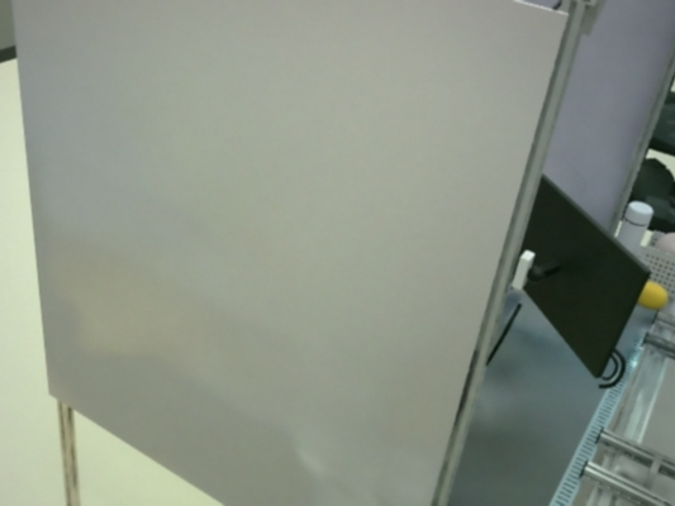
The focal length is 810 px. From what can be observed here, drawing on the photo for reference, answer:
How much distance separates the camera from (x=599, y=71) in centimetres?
228.3

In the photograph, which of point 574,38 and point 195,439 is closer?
point 574,38

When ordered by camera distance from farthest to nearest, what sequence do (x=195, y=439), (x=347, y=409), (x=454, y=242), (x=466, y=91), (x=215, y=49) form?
(x=195, y=439) → (x=347, y=409) → (x=215, y=49) → (x=454, y=242) → (x=466, y=91)

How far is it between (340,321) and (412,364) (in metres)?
0.149

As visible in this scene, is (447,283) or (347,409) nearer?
(447,283)

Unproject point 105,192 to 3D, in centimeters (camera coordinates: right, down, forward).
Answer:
(-47.1, -12.2, 164.2)

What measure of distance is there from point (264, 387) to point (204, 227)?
352mm

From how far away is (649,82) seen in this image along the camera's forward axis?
7.312 ft

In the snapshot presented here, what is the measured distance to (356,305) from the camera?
4.626ft

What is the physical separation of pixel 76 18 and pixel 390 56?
25.55 inches

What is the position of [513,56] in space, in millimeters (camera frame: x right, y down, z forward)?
(232, -260, 1081)

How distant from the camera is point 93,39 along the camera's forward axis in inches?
58.19

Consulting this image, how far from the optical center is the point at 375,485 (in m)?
1.581

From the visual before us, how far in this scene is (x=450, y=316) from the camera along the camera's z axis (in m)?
1.316

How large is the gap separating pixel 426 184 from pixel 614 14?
1261 millimetres

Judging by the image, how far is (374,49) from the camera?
3.882 ft

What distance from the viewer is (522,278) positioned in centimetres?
123.0
